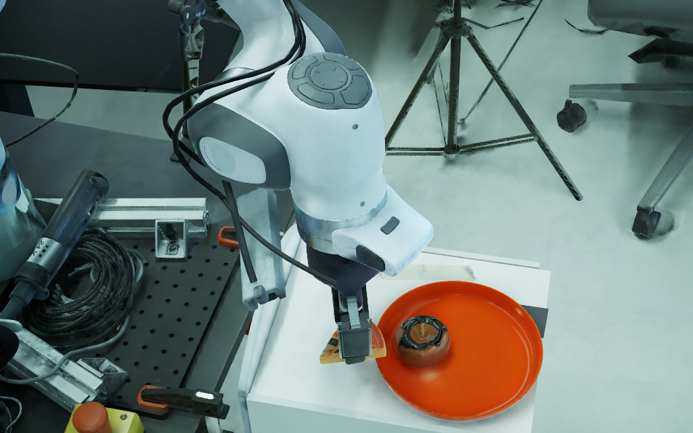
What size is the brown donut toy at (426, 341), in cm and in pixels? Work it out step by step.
True span ≈ 6.0 cm
Opposite edges: (394, 341), (450, 341)
Span in pixels = 450 - 394 = 56 px
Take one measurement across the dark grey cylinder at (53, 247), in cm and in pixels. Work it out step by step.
True span ≈ 4.1 cm
Opposite edges: (38, 239), (67, 255)
Span in pixels = sqrt((67 - 38)^2 + (255 - 239)^2) = 33 px
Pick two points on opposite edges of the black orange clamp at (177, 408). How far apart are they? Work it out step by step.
True span ≈ 10.6 cm
Opposite edges: (139, 406), (228, 412)
Span in pixels = sqrt((228 - 139)^2 + (412 - 406)^2) = 89 px
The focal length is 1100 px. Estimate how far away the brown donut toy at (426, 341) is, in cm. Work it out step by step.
Depth = focal length * true span / span in pixels = 1100 * 6.0 / 56 = 117.9 cm
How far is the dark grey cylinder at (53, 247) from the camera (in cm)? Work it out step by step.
Depth = focal length * true span / span in pixels = 1100 * 4.1 / 33 = 136.7 cm
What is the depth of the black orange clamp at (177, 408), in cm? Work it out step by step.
Depth = focal length * true span / span in pixels = 1100 * 10.6 / 89 = 131.0 cm
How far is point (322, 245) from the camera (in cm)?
100.5
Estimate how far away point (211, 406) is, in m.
1.243
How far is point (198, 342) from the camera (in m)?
1.342
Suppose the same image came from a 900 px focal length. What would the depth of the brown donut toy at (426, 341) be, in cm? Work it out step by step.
Depth = focal length * true span / span in pixels = 900 * 6.0 / 56 = 96.4 cm
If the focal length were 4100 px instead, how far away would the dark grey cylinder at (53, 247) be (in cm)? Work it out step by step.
Depth = focal length * true span / span in pixels = 4100 * 4.1 / 33 = 509.4 cm
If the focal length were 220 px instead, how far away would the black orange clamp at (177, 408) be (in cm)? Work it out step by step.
Depth = focal length * true span / span in pixels = 220 * 10.6 / 89 = 26.2 cm
